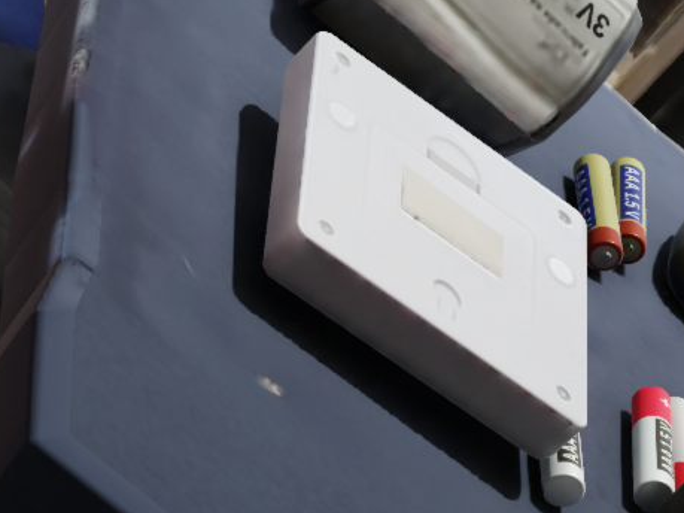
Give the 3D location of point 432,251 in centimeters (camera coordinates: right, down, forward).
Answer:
(2.1, -0.1, 86.9)

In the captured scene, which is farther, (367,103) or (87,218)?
(367,103)

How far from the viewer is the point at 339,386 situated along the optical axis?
842 millimetres

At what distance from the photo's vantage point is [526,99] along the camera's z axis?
0.964 m

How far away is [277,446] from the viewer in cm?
80.4

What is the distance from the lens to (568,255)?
912mm

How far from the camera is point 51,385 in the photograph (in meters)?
0.756

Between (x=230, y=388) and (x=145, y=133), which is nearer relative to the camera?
(x=230, y=388)

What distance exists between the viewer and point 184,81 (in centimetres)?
89.3

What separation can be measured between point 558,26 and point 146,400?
0.737ft

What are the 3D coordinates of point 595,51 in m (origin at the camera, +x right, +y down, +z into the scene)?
(0.064, -0.052, 0.968)

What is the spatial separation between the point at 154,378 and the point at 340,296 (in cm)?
7.1

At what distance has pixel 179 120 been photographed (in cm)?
87.7

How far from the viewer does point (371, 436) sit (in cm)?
83.8

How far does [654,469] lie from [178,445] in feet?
0.556

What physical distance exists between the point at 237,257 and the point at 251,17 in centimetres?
11.1

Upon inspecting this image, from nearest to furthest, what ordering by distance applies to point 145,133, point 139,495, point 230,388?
1. point 139,495
2. point 230,388
3. point 145,133
